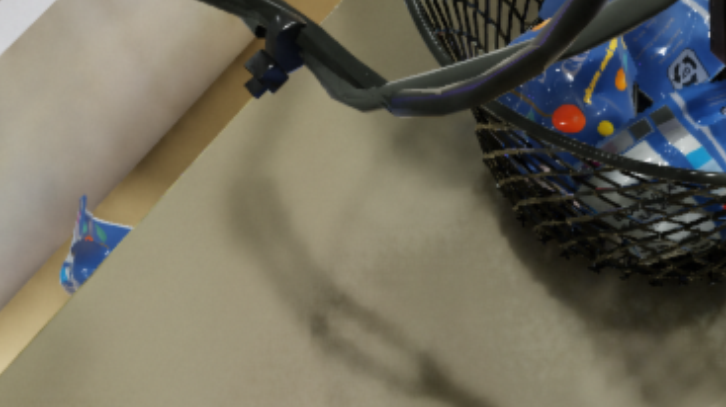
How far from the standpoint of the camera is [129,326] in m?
0.47

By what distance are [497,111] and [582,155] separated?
2.3 cm

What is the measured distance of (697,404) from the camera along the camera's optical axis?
0.44m

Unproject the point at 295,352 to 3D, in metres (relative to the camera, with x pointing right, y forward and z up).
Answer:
(-0.019, 0.463, -0.044)

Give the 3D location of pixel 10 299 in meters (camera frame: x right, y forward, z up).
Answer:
(-0.148, 0.679, -0.040)

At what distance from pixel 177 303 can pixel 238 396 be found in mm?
37

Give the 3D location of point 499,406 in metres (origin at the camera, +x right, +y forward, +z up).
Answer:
(0.039, 0.446, -0.058)

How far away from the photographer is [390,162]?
491 mm

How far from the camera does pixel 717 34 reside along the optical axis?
364 millimetres

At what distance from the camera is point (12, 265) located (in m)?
0.67

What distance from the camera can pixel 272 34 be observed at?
0.930 ft

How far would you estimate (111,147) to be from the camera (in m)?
0.68

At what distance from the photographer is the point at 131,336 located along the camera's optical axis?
47.3cm

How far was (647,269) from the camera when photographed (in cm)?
44.1
